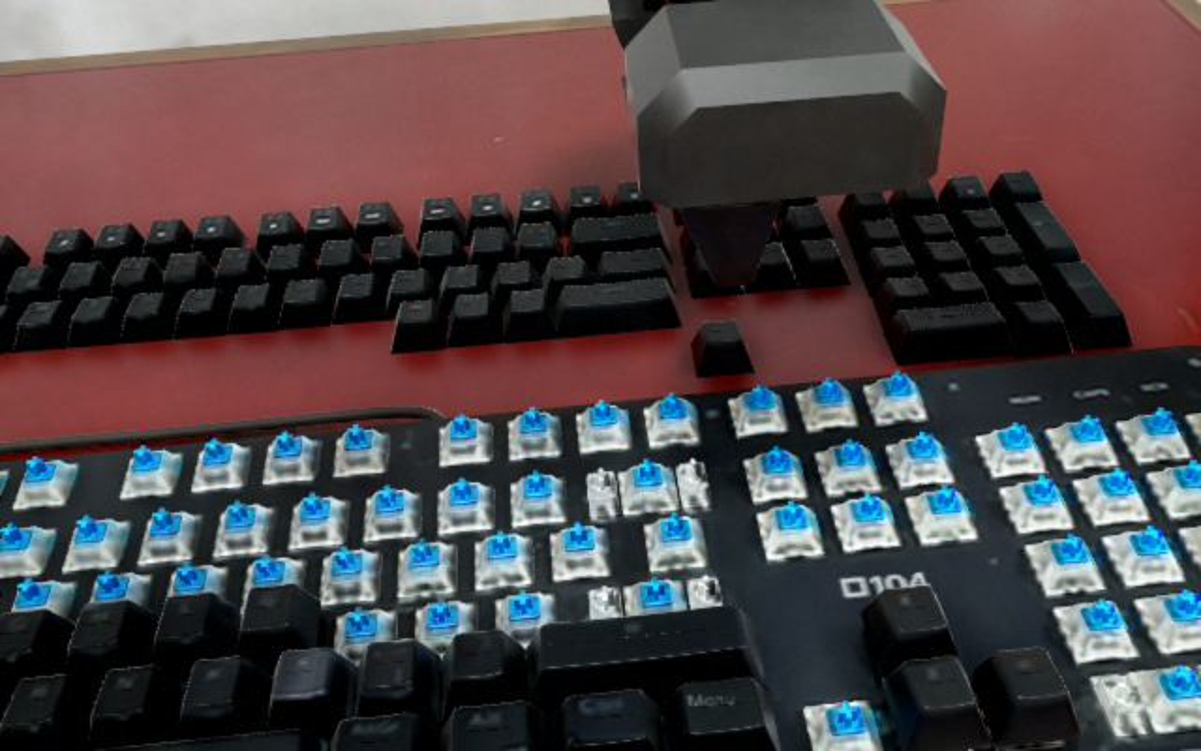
Based on the photo, the length of the wide keycap near column 982, row 329 is estimated at 3.7 cm.
Edge to edge, the keycap near column 723, row 357 spans 1.9 cm.
The camera's distance to the wide keycap near column 982, row 329 comes out to 37.7 cm.
The keycap near column 723, row 357 and the wide keycap near column 982, row 329 sit about 8.0 cm from each other.
